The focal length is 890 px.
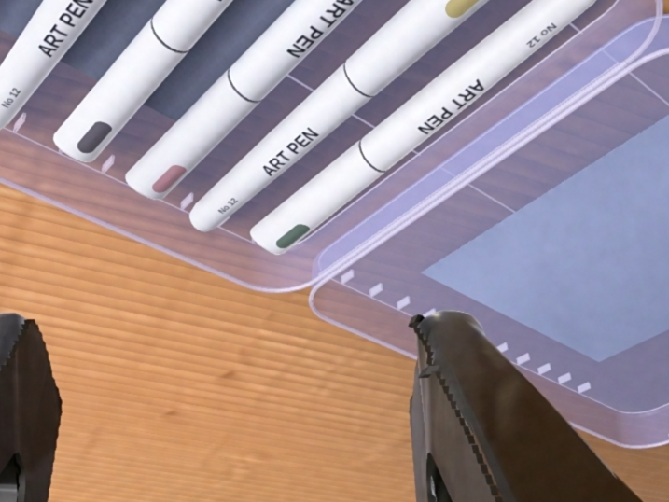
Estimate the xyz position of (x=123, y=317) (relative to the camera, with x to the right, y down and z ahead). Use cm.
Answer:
(-8.2, 2.6, 34.2)

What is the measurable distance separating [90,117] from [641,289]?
0.705 feet

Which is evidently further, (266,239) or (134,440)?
(134,440)

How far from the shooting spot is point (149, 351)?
0.363 m

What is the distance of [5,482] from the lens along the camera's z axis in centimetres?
7.7

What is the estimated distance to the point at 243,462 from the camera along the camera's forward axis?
0.459m

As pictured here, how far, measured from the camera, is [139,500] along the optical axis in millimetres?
496

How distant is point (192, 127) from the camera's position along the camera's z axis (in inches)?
9.58

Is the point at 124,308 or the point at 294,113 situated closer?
the point at 294,113

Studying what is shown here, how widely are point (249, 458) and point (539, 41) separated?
29.5 cm

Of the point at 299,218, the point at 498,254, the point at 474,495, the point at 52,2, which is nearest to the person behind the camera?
the point at 474,495

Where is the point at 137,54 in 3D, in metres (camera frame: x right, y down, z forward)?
(-0.049, -0.049, 0.223)

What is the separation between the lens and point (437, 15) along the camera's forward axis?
0.709 ft

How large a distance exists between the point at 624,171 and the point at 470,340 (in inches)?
8.85

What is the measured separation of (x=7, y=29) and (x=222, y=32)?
5.5 cm

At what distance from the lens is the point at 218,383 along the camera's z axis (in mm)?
388

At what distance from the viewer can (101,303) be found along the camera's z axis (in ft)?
1.094
